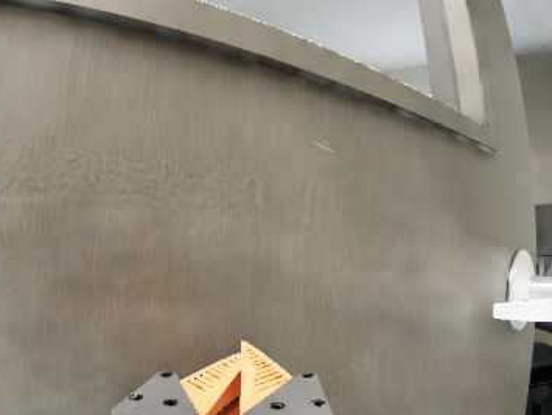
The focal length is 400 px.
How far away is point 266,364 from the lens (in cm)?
12.6

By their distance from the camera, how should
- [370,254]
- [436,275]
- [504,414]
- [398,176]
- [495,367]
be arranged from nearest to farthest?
[370,254], [398,176], [436,275], [495,367], [504,414]

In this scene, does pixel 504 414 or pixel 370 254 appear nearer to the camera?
pixel 370 254

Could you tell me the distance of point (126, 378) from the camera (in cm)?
13.5

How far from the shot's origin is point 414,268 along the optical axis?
24.9cm

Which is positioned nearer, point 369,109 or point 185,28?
point 185,28

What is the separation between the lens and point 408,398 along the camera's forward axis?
0.239m

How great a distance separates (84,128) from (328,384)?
0.559 feet

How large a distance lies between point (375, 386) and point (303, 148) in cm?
14.7

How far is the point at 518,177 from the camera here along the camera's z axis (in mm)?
395

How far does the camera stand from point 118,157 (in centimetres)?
14.2

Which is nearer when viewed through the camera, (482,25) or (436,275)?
(436,275)

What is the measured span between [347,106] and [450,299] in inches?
6.56

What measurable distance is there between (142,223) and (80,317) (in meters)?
0.043

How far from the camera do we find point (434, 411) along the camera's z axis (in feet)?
0.852

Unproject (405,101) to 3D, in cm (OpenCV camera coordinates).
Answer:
(8.5, -6.9, 24.4)

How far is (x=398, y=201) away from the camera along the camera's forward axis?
0.243m

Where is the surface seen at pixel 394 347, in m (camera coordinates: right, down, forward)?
(0.074, 0.088, 0.231)

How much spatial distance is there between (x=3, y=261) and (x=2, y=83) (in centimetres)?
6.3

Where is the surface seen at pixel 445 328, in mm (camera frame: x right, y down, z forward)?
(127, 92, 271)

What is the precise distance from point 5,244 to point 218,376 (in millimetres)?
85

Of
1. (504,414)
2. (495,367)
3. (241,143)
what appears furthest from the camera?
(504,414)

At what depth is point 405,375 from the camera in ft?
0.779
